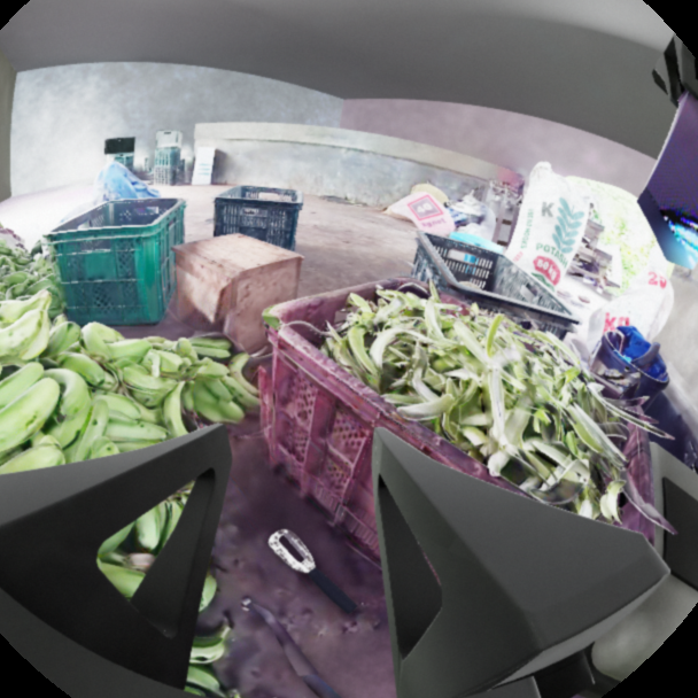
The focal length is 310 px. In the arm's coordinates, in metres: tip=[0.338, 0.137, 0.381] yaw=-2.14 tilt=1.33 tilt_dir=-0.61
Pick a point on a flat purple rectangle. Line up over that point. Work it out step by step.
Flat purple rectangle: pixel (659, 201)
Going straight down, the gripper lands at: (280, 612)
Error right in the image ≈ 0.145 m
Error up in the image ≈ 0.038 m
Image right, in the arm's axes = (cos(yaw), sin(yaw)) = (cos(-2.14), sin(-2.14)) = (-0.539, -0.842)
Image up, in the arm's axes = (-sin(yaw), cos(yaw)) = (0.842, -0.539)
Move = error right * image right + error up * image up = 0.145 * (-0.539, -0.842) + 0.038 * (0.842, -0.539) = (-0.046, -0.143) m
Target = tip + move = (0.338, 0.137) + (-0.046, -0.143) = (0.292, -0.006) m
Length of the move = sqrt((-0.046)^2 + (-0.143)^2) = 0.150 m
Already lined up (within 0.02 m)? 0.150 >= 0.02, so no
